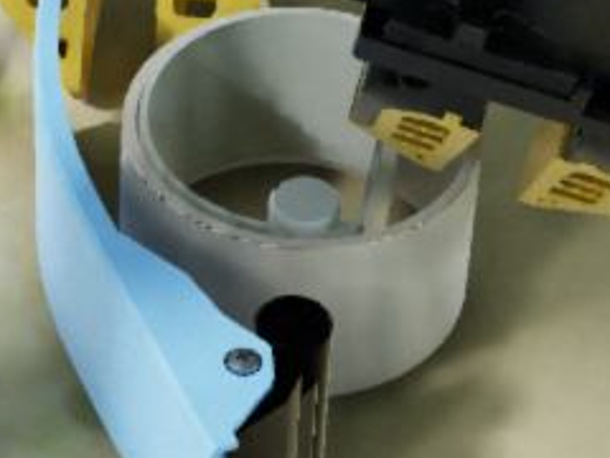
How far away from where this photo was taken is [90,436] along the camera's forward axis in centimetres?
78.9

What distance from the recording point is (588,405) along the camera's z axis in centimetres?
80.3

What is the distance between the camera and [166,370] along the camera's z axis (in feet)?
2.398

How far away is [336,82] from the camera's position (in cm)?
82.9

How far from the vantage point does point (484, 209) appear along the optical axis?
0.846 m

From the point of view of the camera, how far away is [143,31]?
0.885 metres

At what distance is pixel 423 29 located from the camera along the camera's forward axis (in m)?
0.699

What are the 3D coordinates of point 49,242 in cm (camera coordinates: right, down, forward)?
(-5.9, 0.3, 79.7)

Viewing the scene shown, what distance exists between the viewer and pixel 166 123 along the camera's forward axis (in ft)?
2.674

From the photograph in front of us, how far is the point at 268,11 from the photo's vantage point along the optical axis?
814 mm
